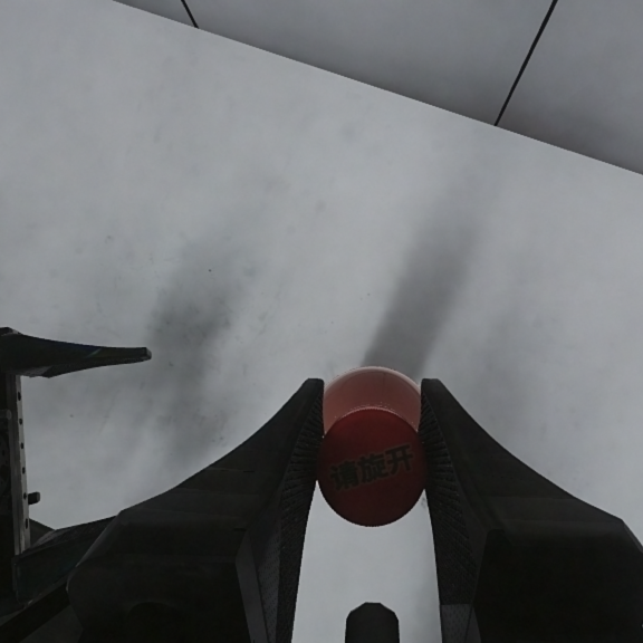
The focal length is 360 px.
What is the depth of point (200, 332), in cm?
39.3
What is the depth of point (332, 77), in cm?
43.5
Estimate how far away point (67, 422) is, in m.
0.383
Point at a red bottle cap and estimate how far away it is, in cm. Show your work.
Location: (377, 468)
Edges: (331, 426), (412, 507)
Size in pixels = √((412 − 331)² + (507 − 426)²) = 115 px
Real size ≈ 2.9 cm
Distance = focal length × real size ÷ size in pixels = 360 × 2.9 ÷ 115 = 9.1 cm
